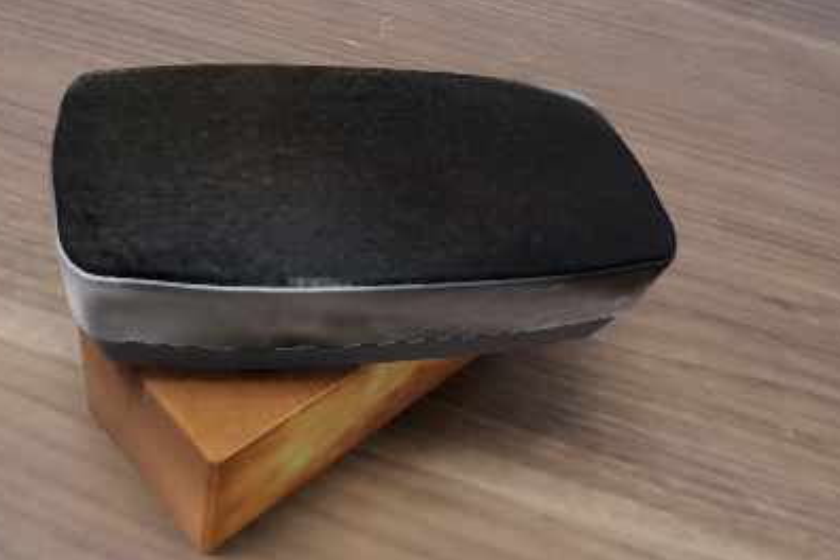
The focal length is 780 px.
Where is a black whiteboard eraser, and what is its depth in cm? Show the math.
Location: (499, 234)
Opposite edges: (53, 216), (668, 216)
Size in pixels = 668 - 53 = 615 px
Physical size ~ 11.0 cm
Depth = focal length * physical size / size in pixels = 780 * 11.0 / 615 = 14.0 cm
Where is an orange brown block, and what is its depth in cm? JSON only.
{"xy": [236, 416], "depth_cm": 13.6}
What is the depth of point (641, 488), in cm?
19.1
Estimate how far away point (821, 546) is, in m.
0.190
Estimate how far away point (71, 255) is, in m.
0.116
